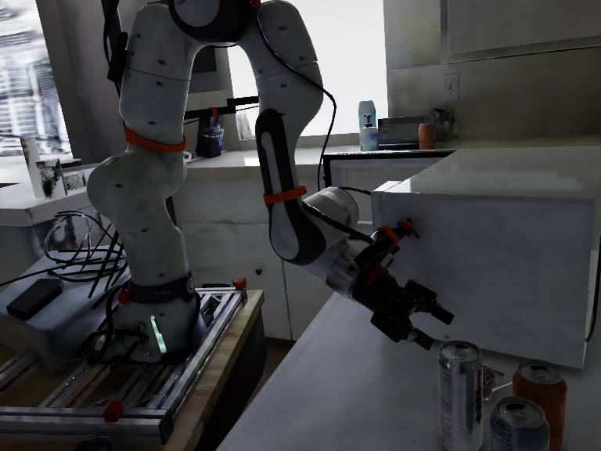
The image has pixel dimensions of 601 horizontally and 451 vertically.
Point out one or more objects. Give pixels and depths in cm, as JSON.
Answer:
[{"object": "soap bottle", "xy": [371, 134], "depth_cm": 198.8}, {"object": "dark blue container", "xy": [210, 149], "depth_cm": 248.2}, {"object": "silver can", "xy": [463, 395], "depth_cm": 62.0}, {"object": "orange soda can", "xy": [424, 134], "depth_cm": 189.3}]

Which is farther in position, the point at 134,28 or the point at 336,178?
the point at 336,178

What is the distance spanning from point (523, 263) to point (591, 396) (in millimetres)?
230

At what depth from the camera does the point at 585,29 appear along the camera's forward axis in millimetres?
1642

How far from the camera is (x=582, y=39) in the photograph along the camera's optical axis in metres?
1.664

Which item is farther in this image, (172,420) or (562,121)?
(562,121)

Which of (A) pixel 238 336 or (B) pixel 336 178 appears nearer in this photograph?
(A) pixel 238 336

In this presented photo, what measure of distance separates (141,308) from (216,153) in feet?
5.728

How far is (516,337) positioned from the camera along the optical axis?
83.0 cm

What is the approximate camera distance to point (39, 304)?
1031 millimetres

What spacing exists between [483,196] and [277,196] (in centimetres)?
35.3

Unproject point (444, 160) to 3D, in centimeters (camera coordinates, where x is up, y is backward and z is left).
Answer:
(16.3, -116.1, -36.1)

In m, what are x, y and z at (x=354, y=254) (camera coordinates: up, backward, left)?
(-0.053, -0.842, -0.099)

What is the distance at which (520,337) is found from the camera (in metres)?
0.825

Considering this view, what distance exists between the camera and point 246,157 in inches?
93.77

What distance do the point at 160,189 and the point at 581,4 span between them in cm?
163.5

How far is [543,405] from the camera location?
602 millimetres

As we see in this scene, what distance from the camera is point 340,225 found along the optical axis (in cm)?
70.1
